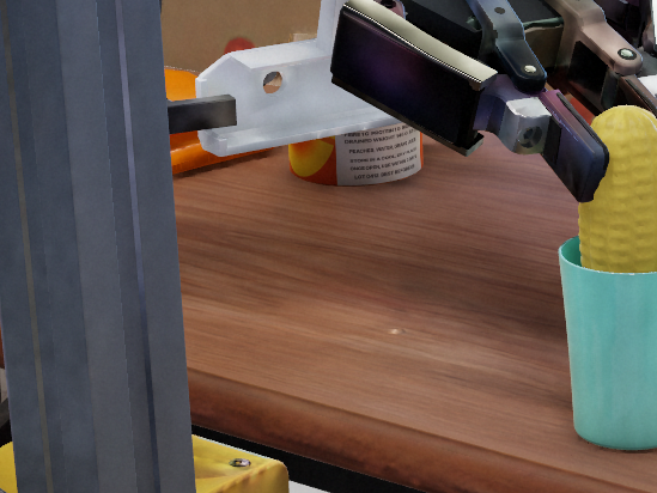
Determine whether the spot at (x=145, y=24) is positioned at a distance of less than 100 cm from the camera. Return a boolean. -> True
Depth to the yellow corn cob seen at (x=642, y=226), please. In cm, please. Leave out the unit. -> 78.9
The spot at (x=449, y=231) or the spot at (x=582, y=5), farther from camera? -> spot at (x=449, y=231)
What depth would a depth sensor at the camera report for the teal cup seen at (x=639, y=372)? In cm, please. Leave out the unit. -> 80.3
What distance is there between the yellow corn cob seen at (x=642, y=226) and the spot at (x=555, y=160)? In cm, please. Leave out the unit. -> 3.7
